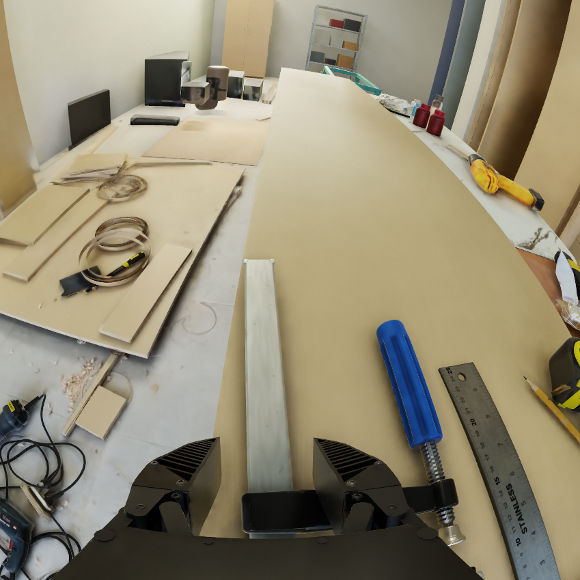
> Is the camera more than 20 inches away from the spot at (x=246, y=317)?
no
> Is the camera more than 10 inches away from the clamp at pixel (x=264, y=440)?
no
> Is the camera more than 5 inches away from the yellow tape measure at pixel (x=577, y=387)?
yes
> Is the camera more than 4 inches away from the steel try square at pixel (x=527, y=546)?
yes
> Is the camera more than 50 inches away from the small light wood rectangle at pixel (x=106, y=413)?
no
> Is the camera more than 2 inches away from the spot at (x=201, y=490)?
yes
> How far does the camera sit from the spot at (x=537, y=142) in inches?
45.2 inches
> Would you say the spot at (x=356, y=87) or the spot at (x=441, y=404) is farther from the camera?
the spot at (x=356, y=87)
